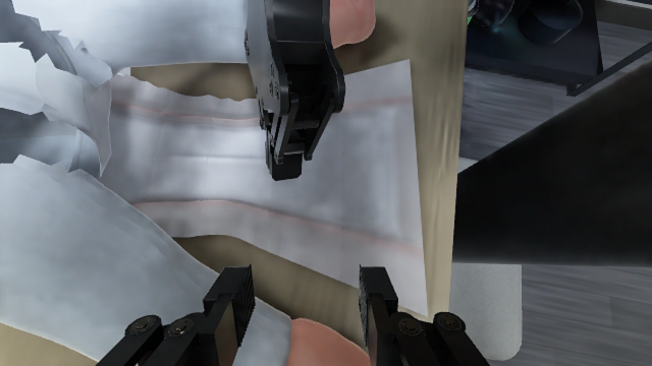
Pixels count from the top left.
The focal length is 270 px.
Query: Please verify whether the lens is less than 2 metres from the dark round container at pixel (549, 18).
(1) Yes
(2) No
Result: 1
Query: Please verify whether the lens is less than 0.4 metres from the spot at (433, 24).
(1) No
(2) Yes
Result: 2
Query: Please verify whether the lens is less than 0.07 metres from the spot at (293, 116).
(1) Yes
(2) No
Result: 2
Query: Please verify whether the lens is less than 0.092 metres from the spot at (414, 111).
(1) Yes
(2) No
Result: 2
